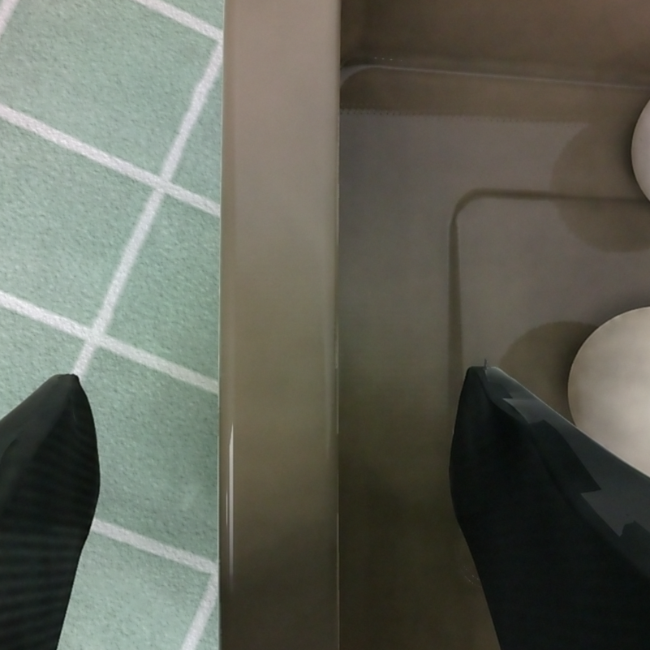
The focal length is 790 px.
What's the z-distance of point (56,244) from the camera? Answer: 18.0cm
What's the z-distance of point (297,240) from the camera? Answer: 10.0cm
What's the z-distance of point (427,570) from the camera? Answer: 19.3cm
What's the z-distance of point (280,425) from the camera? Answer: 9.7cm
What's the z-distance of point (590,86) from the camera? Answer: 21.4cm
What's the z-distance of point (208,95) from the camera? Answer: 19.2cm
